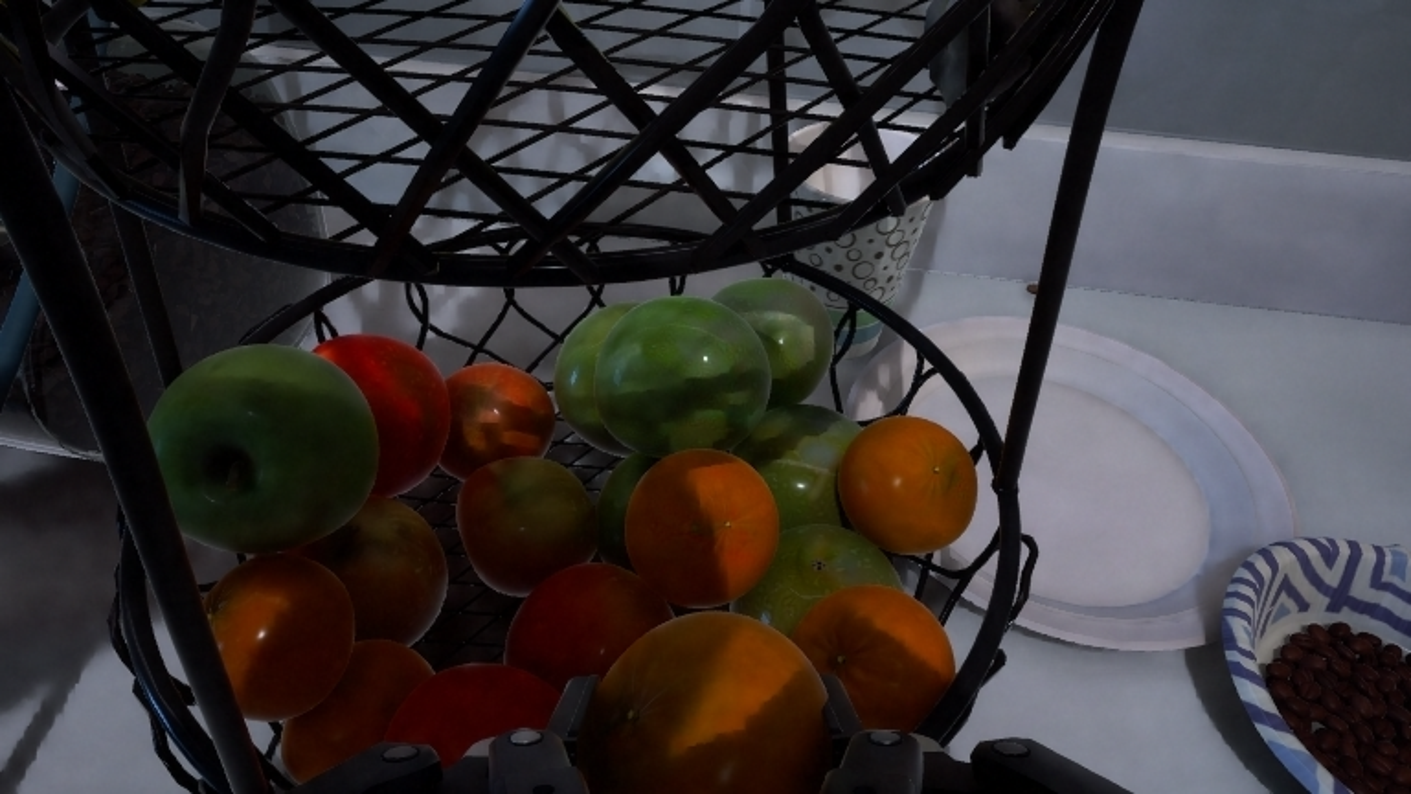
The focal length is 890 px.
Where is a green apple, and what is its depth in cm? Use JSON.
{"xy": [287, 486], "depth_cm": 27.5}
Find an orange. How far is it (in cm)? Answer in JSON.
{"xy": [934, 499], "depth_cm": 31.9}
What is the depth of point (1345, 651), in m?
0.385
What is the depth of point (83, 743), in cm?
33.9
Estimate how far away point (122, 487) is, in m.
0.148
